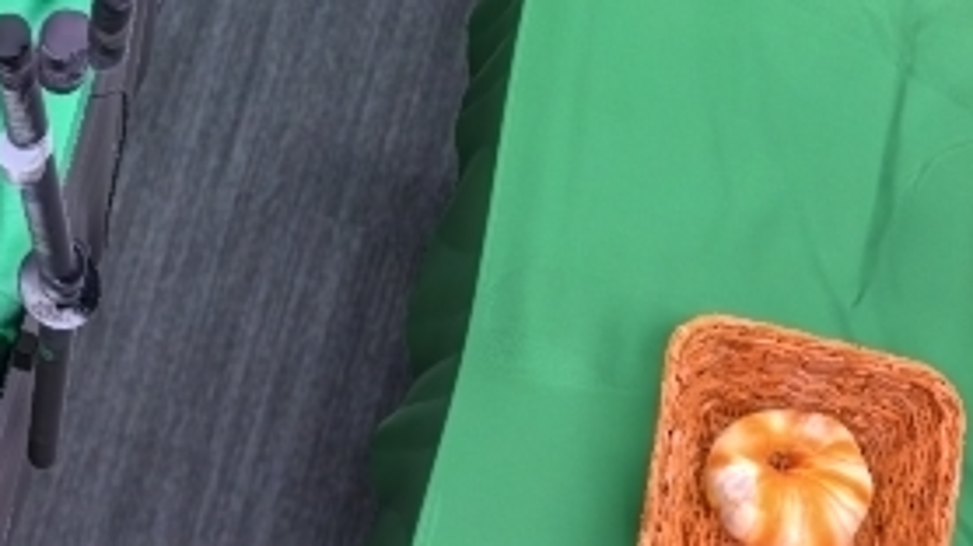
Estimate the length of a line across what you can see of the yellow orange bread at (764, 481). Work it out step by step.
True size ≈ 10.9 cm
Edge pixels: (703, 481), (870, 481)
Size in the image = 870 - 703 = 167 px
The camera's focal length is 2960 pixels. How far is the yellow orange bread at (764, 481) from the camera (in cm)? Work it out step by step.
Depth = focal length · true size / size in the image = 2960 · 10.9 / 167 = 193.2 cm
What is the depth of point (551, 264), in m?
2.068
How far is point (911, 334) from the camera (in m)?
2.059
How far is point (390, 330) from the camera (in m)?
2.760
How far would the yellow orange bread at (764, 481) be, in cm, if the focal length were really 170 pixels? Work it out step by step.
Depth = focal length · true size / size in the image = 170 · 10.9 / 167 = 11.1 cm
